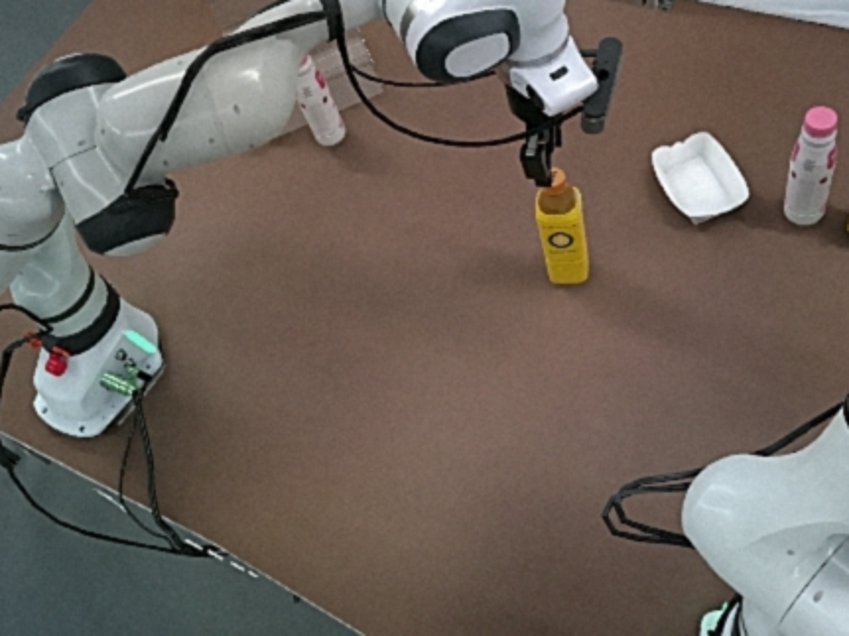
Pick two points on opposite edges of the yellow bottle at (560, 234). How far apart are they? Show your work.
True size ≈ 5.9 cm
Edges: (542, 237), (584, 232)
Size in the image = √((584 - 542)² + (237 - 232)²) = 42 px
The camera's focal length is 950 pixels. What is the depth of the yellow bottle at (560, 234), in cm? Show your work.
Depth = focal length × true size / size in the image = 950 × 5.9 / 42 = 133.5 cm
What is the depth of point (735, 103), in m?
1.538
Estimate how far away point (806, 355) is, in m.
1.280
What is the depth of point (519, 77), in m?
1.037
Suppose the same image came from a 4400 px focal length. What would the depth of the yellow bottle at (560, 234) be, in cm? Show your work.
Depth = focal length × true size / size in the image = 4400 × 5.9 / 42 = 618.1 cm
